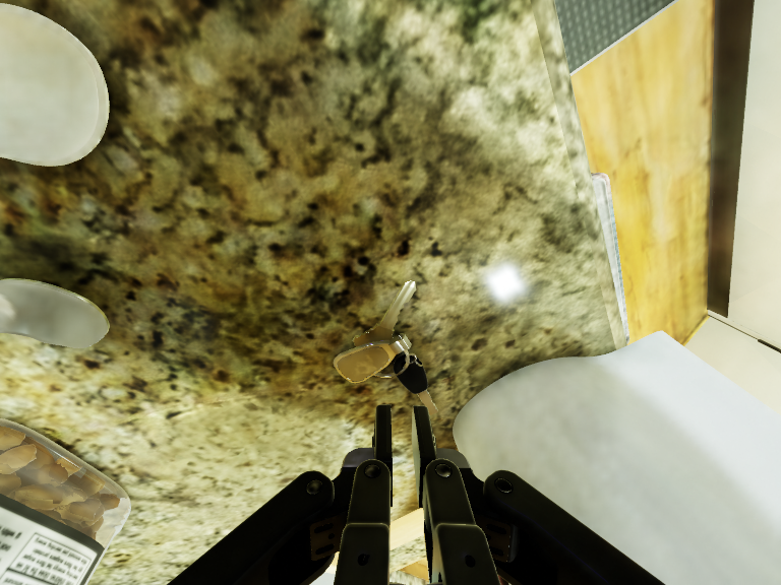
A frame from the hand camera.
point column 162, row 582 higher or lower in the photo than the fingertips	lower
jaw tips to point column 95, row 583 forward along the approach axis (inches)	3
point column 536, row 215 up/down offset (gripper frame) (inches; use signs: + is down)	-4
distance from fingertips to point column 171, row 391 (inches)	5
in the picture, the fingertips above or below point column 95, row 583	above
